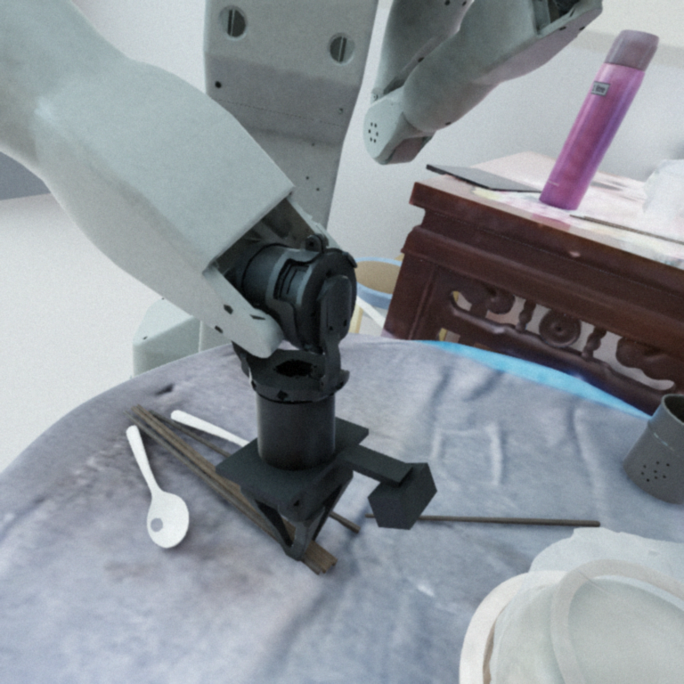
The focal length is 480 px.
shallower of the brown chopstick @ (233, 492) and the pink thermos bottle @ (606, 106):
The brown chopstick.
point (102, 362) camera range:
147 centimetres.
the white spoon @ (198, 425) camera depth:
49 centimetres.
